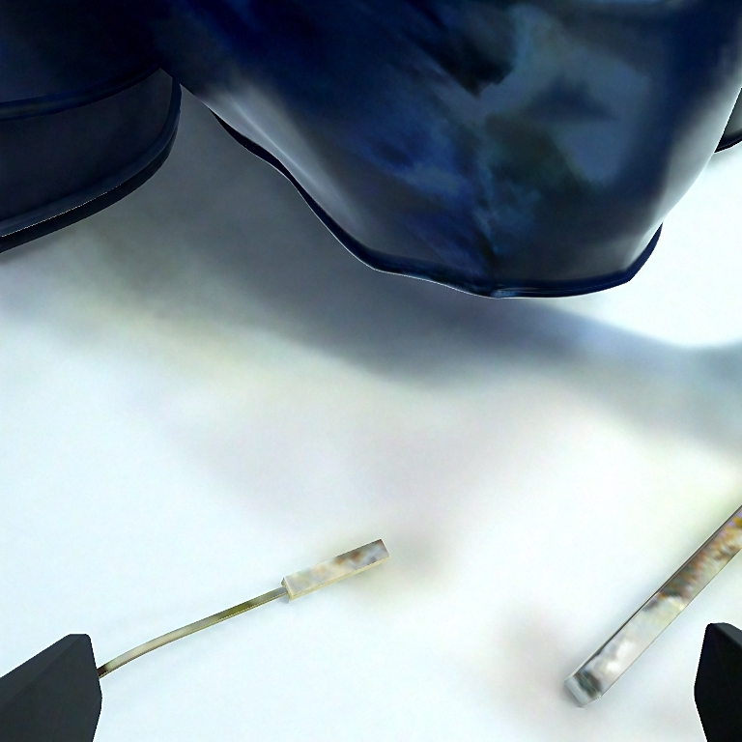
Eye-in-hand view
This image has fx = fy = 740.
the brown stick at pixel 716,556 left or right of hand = right
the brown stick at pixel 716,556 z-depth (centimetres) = 35
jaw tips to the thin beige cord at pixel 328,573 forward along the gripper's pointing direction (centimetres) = 17
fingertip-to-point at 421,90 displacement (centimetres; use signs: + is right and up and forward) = +1, +7, +18
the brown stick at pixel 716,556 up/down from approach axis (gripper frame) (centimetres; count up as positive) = -13
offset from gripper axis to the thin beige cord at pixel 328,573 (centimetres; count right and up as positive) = -2, -12
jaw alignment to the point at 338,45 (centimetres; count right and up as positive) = -2, +9
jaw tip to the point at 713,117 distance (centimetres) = 29
